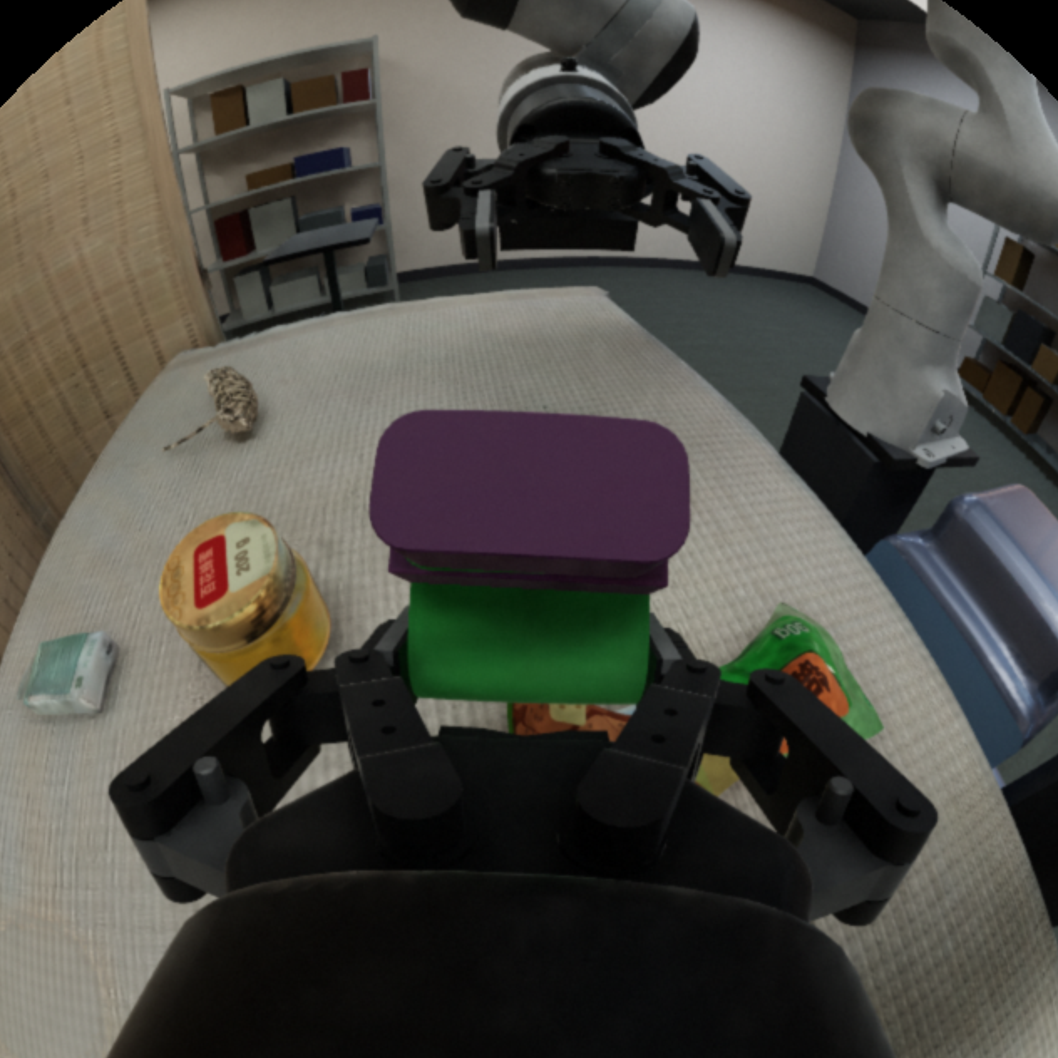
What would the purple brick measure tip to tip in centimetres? about 6.0 centimetres
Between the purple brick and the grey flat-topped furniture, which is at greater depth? the grey flat-topped furniture
